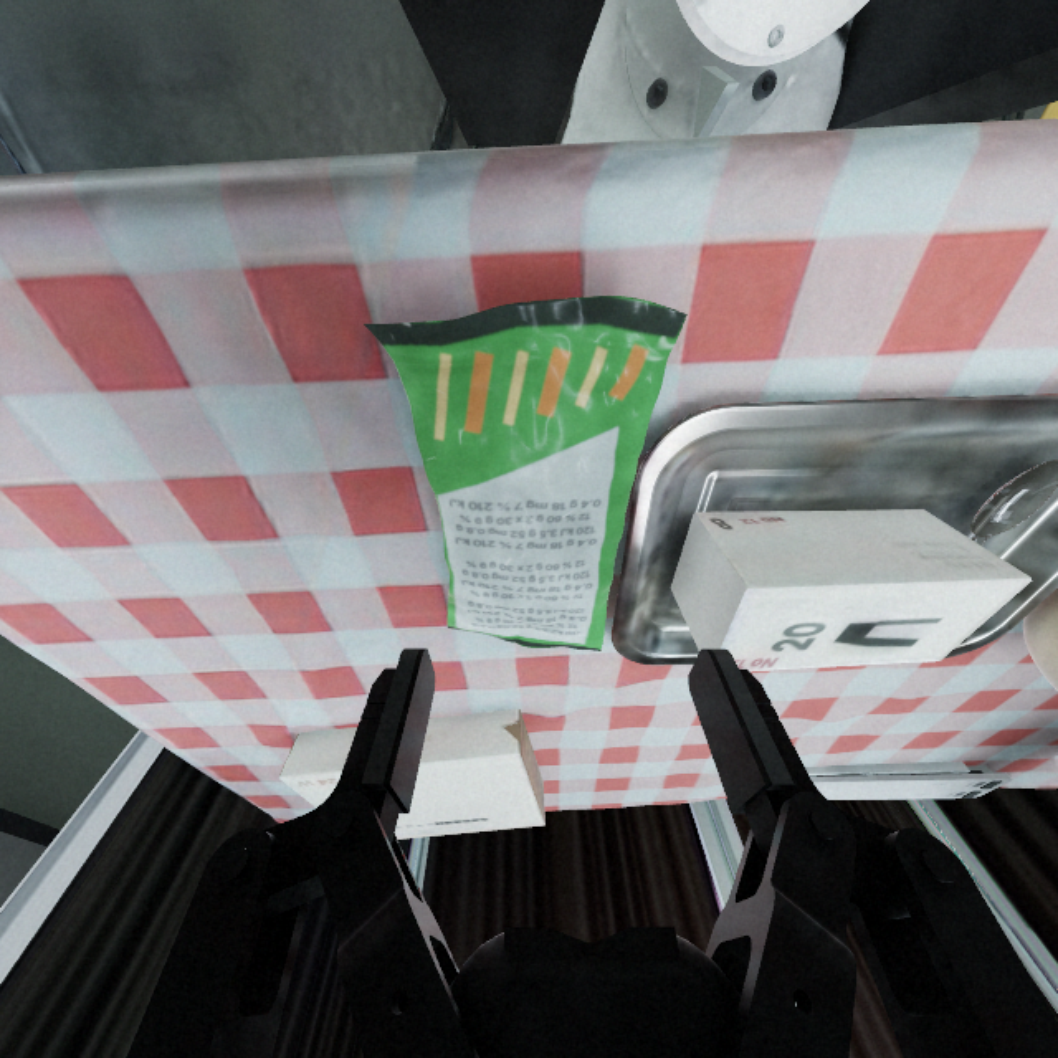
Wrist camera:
How far from the long flat white bar at (873,786) is the transparent spoon at (1029,500)?
=> 391mm
Tell me if the small white box at (924,610) would slide into a 180mm opening without touching the sides.
=> Yes
Which of the long flat white bar at (873,786) and the green snack bag is the camera farther from?
=> The long flat white bar
Which of the transparent spoon and the small white box at (924,610) is at the front, depth-wise?
=> The small white box
